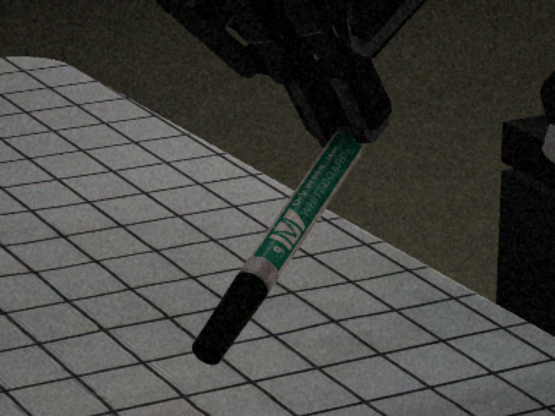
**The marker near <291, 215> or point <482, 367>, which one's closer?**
The marker near <291, 215>

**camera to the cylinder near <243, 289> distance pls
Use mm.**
978 mm

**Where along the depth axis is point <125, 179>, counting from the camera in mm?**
1472 mm

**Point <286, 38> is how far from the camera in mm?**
1055 mm

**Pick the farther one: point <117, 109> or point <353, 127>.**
Point <117, 109>

